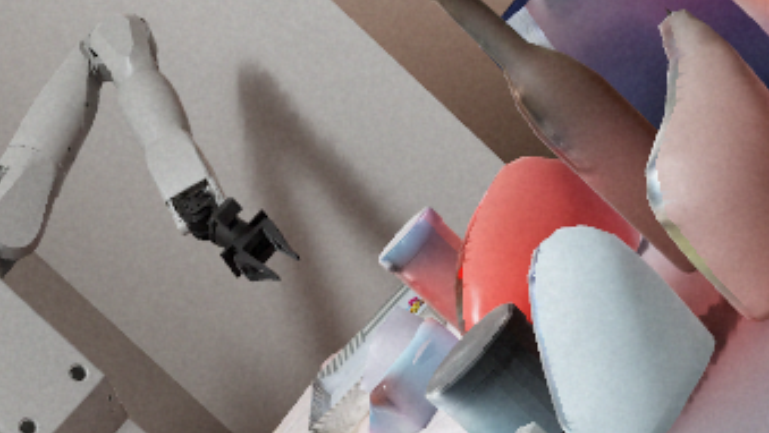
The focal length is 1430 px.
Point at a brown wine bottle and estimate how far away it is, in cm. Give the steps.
Location: (572, 105)
Edges: (544, 144), (605, 80)
Span in pixels = √((605 - 544)² + (144 - 80)²) = 88 px
Actual span ≈ 7.3 cm
Depth = focal length × actual span / span in pixels = 1430 × 7.3 / 88 = 118.6 cm
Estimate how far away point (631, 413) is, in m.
0.96
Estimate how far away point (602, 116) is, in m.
1.16
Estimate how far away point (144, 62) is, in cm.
258.8
